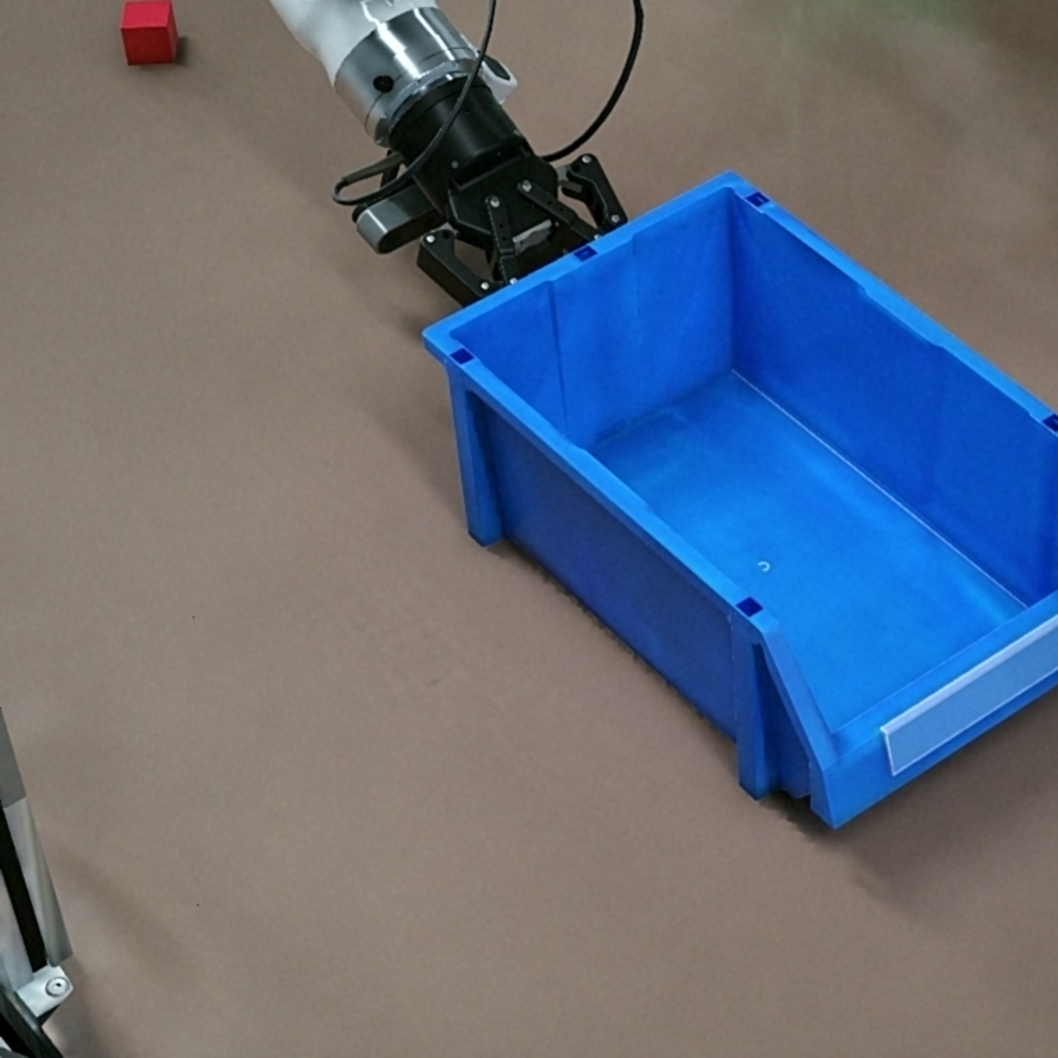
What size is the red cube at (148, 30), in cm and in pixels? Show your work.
True span: about 4.9 cm
Edge pixels: (147, 0), (150, 64)
Span in the image = sqrt((150 - 147)^2 + (64 - 0)^2) = 64 px
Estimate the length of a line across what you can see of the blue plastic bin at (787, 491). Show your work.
True span: about 41.2 cm
Edge pixels: (543, 268), (1018, 709)
Span in the image = sqrt((1018 - 543)^2 + (709 - 268)^2) = 648 px
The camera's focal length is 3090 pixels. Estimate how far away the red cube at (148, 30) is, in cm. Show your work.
Distance from the camera = focal length * true span / span in the image = 3090 * 4.9 / 64 = 236.6 cm
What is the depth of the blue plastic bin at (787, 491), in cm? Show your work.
Distance from the camera = focal length * true span / span in the image = 3090 * 41.2 / 648 = 196.5 cm
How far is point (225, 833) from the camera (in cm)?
181.3
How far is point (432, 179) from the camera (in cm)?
200.0
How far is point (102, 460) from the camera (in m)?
2.047
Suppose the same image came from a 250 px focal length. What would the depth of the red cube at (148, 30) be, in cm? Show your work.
Distance from the camera = focal length * true span / span in the image = 250 * 4.9 / 64 = 19.1 cm
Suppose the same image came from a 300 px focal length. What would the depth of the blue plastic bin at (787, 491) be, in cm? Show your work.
Distance from the camera = focal length * true span / span in the image = 300 * 41.2 / 648 = 19.1 cm
